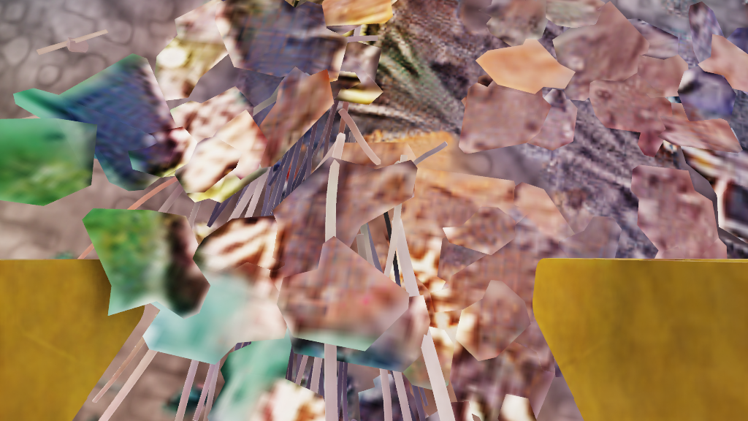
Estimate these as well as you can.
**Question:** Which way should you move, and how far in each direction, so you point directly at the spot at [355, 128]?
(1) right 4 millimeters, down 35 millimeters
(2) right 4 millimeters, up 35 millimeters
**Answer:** 2

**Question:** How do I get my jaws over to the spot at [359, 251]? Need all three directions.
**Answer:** Right 5 millimeters, up 4 millimeters, forward 12 millimeters

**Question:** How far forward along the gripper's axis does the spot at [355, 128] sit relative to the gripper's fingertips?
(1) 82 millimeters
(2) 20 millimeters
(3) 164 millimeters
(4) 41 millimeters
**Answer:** 2

